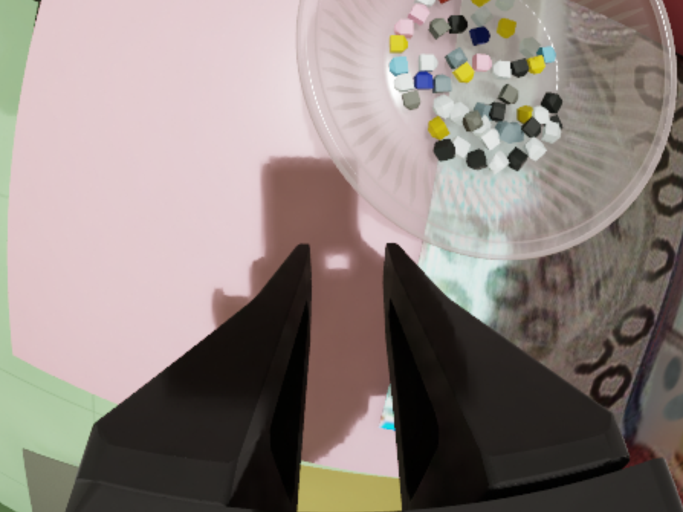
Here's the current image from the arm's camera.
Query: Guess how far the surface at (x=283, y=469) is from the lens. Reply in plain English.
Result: Depth: 8.8 centimetres.
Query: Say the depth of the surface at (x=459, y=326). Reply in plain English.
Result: The surface at (x=459, y=326) sits about 6.9 centimetres away.
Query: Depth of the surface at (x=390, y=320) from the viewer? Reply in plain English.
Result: It's roughly 10.5 centimetres from the lens.
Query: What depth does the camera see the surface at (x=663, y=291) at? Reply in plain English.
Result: Somewhere near 22.8 centimetres.
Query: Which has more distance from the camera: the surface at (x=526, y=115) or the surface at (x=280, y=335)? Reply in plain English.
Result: The surface at (x=526, y=115) is farther.
